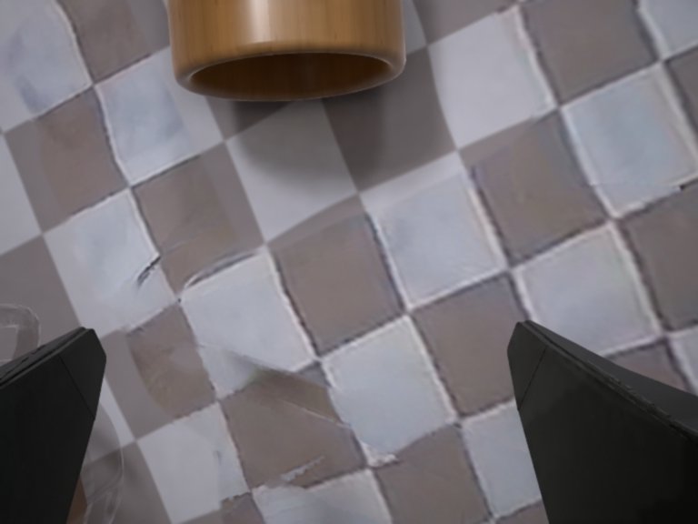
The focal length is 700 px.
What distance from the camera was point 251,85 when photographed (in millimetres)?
244

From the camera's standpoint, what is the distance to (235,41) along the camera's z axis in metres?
0.185

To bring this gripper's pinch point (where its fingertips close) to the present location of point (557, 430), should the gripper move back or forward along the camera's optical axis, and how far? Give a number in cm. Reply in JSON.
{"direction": "back", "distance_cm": 1.9}

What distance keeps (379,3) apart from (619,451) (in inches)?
5.51

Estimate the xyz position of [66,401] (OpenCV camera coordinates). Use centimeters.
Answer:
(-5.2, 2.6, 12.9)

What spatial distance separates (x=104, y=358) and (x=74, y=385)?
1.8cm

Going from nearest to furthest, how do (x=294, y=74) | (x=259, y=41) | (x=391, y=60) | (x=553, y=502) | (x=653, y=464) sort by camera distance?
(x=653, y=464) → (x=553, y=502) → (x=259, y=41) → (x=391, y=60) → (x=294, y=74)

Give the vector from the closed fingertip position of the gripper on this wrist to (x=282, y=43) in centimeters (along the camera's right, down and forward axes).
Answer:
(-0.9, -6.8, 4.0)

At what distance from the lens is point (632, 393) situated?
98 millimetres

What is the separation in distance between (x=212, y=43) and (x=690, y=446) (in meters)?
0.153

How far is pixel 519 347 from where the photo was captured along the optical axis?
0.145 metres

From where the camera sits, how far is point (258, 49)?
184mm

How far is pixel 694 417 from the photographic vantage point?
8.9 centimetres

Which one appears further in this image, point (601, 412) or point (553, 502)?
point (553, 502)

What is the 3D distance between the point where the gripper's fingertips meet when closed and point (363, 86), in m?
0.121

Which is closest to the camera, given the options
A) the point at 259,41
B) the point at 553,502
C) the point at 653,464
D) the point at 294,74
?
the point at 653,464

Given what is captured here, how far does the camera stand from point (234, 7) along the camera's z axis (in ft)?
0.604

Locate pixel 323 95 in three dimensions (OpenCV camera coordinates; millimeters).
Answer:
(-9, -59, 249)

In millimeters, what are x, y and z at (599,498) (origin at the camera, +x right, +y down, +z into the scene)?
(39, 36, 108)

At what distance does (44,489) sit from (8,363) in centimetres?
2.3

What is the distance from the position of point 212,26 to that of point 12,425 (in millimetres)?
119

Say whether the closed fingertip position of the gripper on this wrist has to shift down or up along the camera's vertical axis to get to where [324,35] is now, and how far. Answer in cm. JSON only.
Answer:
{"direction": "up", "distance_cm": 7.1}

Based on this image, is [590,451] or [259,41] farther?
[259,41]

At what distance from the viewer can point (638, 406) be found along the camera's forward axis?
0.095 meters

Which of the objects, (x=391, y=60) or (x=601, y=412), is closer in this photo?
(x=601, y=412)

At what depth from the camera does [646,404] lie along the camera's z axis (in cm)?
9.4
